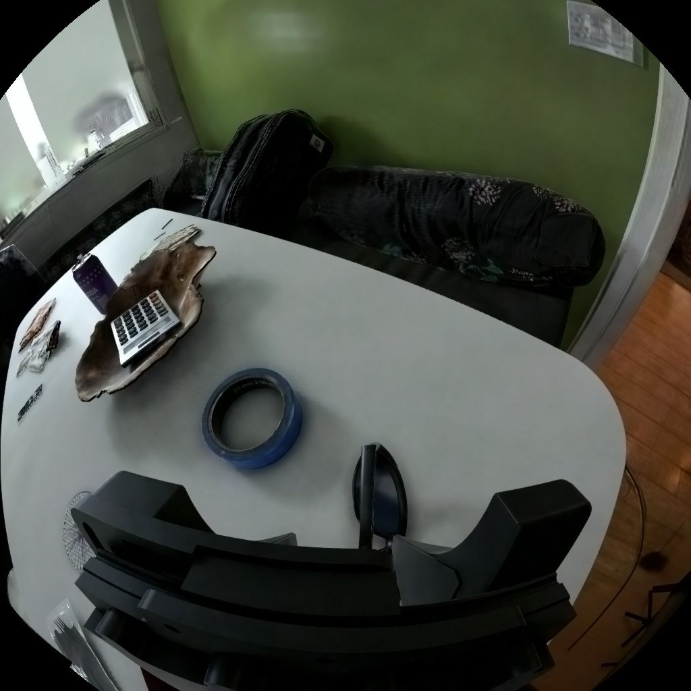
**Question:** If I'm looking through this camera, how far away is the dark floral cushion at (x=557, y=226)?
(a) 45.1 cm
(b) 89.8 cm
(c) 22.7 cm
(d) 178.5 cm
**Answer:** (a)

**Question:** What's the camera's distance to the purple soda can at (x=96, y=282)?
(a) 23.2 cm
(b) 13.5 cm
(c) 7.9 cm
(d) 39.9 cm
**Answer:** (d)

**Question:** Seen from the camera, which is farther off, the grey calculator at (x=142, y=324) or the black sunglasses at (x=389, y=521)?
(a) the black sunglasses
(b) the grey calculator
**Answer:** (b)

